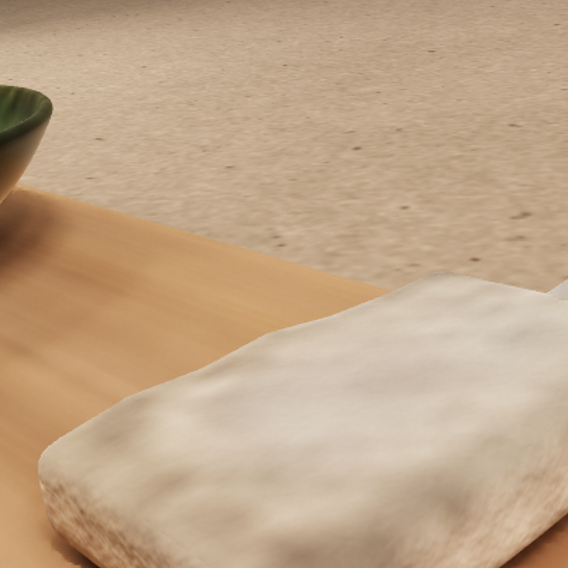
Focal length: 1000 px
**Question:** How much distance lies between the surface at <165, 248> and the surface at <382, 305>, point to point? Answer in centimetres.
**Answer:** around 13.7cm

**Question:** How much distance lies between the white sponge at <322, 458> and the surface at <334, 448>, point to point? Answer in centimetres.
**Answer:** around 0.3cm

**Question:** How much distance lies between the surface at <510, 167> and the surface at <477, 513>, point to point? Answer in centimetres.
**Answer:** around 194.0cm

**Question:** How much distance lies between the surface at <327, 212> and the surface at <73, 275>, point to point? Answer in centimetres.
**Answer:** around 155.3cm

**Question:** In terms of distance from the camera, does the surface at <73, 275> exceed the white sponge at <322, 458>? Reply YES or NO.
**Answer:** YES

**Question:** The surface at <510, 167> nearer to the lens than the surface at <334, 448>? Reply YES or NO.
**Answer:** NO

**Question:** Estimate the distance from the camera to the surface at <327, 212>. Answer in centimetres.
**Answer:** around 186.1cm

**Question:** Find which of the surface at <477, 513> and the surface at <382, 305> lies farther from the camera.
**Answer:** the surface at <382, 305>

